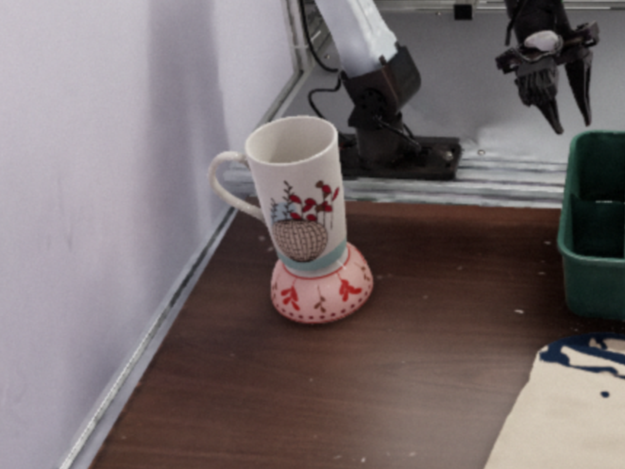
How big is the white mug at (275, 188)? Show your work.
Physical size ≈ 14.6 cm
Edges: (269, 122), (283, 263)
Apparent size = √((283 - 269)² + (263 - 122)²) = 142 px
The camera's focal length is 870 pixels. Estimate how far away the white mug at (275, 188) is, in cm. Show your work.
Distance = focal length · physical size / apparent size = 870 · 14.6 / 142 = 89.5 cm
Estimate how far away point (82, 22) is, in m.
0.856
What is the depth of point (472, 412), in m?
0.791
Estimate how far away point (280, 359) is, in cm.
87.4
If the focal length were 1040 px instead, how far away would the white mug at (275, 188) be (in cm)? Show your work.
Distance = focal length · physical size / apparent size = 1040 · 14.6 / 142 = 106.9 cm
